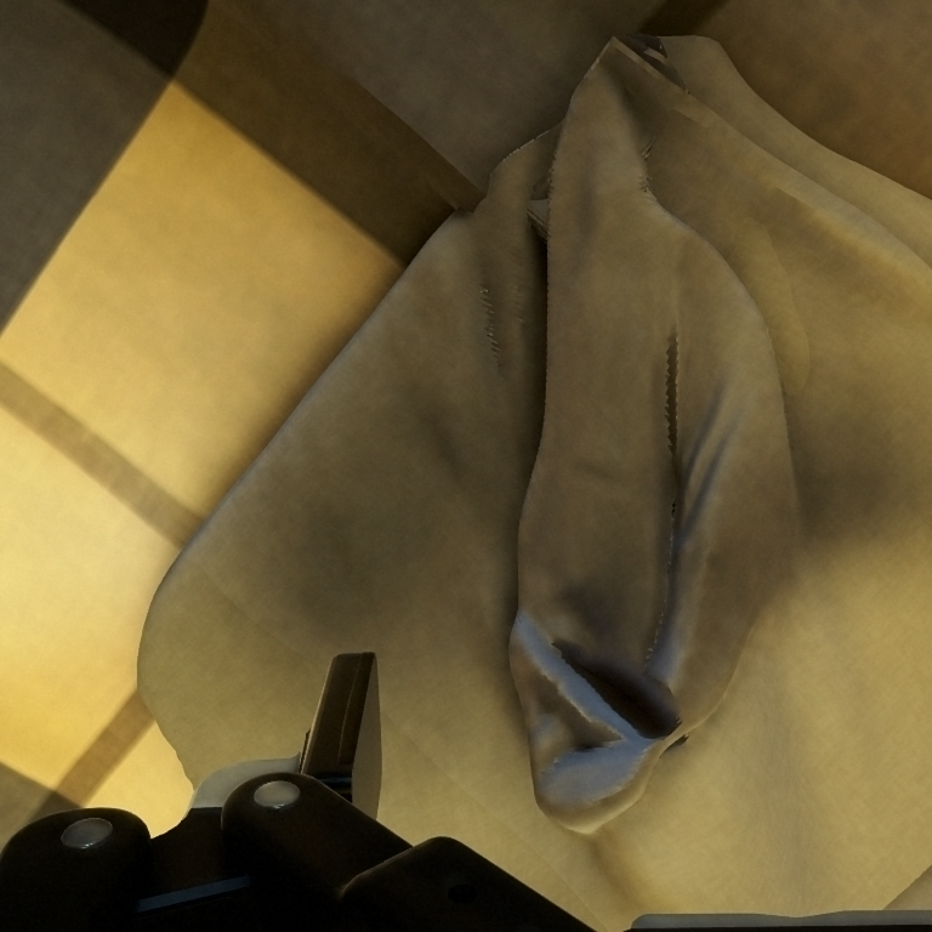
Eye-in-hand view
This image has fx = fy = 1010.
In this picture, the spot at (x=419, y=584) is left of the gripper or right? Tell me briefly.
It's left for the spot at (x=419, y=584).
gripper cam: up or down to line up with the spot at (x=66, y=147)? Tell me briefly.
Up.
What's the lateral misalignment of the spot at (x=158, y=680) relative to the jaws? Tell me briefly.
I'd say 10.1 cm left.
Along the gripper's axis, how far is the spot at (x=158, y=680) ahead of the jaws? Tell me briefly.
Approximately 6.4 cm.
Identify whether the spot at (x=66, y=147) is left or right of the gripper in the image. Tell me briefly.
The answer is left.
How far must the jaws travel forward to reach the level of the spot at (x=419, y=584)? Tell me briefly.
Around 5.1 cm to go.
